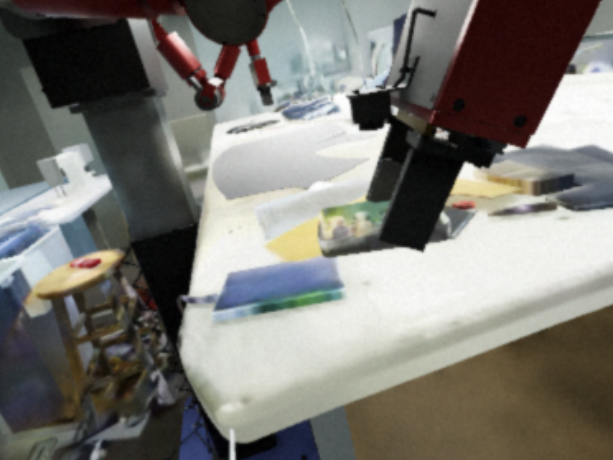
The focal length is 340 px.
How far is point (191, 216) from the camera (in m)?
0.82
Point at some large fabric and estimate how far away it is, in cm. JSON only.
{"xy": [236, 175], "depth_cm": 87.5}
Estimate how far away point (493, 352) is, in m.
0.98
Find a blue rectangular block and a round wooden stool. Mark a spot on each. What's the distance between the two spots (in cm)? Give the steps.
Blue rectangular block: at (317, 277), depth ~ 33.8 cm
Round wooden stool: at (111, 262), depth ~ 123.6 cm
Offset in the image plane ~ 71.5 cm
Depth offset = 123.6 - 33.8 = 89.8 cm
Distance = sqrt(offset in the image plane**2 + depth offset**2) = sqrt(71.5**2 + 89.8**2) = 114.8 cm
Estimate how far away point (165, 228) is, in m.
0.80
